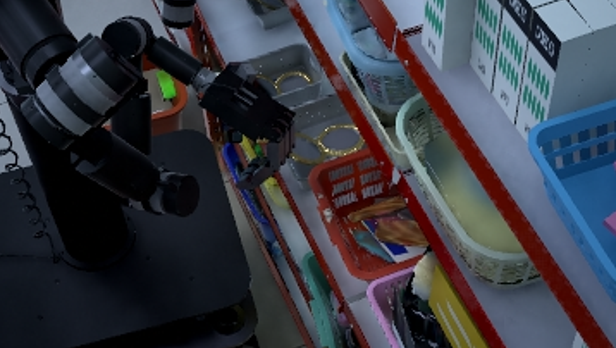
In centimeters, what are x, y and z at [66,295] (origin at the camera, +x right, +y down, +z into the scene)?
(-56.3, 28.3, 245.2)

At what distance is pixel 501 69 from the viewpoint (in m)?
1.38

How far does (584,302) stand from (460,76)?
38.0 centimetres

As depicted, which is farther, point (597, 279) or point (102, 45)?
point (102, 45)

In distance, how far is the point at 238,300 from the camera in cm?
242.1

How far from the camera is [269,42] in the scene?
8.044ft

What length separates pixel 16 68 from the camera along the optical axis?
1.62m

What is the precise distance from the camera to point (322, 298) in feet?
7.37

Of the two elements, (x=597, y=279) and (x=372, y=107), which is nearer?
(x=597, y=279)

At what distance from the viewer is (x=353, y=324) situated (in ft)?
6.48

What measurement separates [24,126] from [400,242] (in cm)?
78.8

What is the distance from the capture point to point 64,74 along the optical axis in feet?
5.11

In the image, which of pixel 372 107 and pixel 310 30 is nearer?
pixel 372 107

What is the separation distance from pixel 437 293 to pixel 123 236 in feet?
3.28

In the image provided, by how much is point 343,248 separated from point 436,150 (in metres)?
0.36

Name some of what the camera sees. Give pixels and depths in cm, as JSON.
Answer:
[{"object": "red basket", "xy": [322, 192], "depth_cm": 203.7}, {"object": "light blue basket", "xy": [339, 24], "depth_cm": 170.4}, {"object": "pale green basket", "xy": [415, 104], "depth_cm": 168.4}]

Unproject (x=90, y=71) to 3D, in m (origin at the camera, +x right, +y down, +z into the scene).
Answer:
(-0.318, -0.150, 1.543)

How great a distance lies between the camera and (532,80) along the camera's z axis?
130.1 cm
